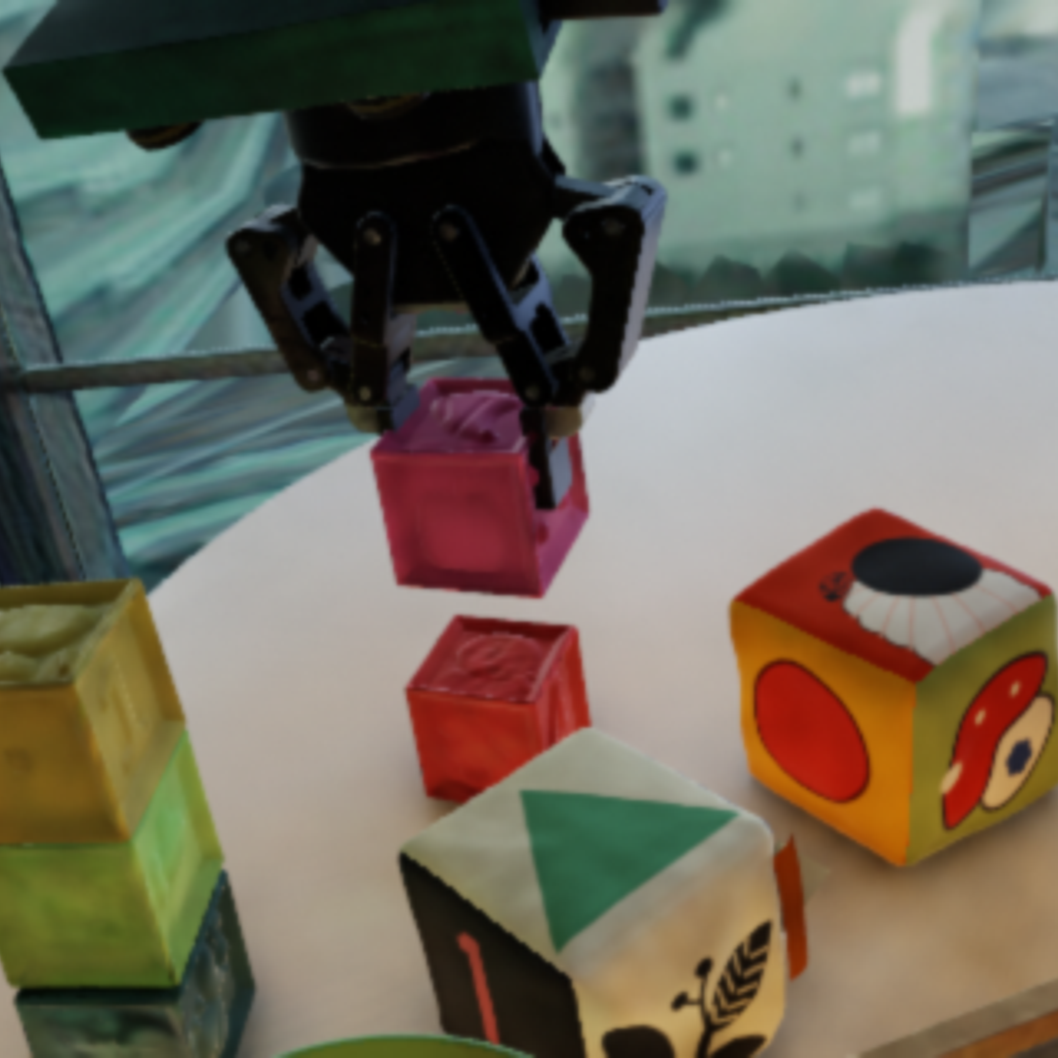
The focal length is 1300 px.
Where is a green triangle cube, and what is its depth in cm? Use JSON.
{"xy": [636, 930], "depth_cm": 33.3}
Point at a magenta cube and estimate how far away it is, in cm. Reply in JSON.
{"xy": [481, 514], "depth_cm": 42.2}
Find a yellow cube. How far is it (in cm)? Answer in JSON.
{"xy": [38, 762], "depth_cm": 35.4}
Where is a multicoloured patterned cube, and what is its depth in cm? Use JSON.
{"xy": [900, 643], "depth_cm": 41.3}
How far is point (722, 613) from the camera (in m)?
0.59
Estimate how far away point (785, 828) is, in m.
0.47
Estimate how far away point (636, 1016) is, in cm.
33.7
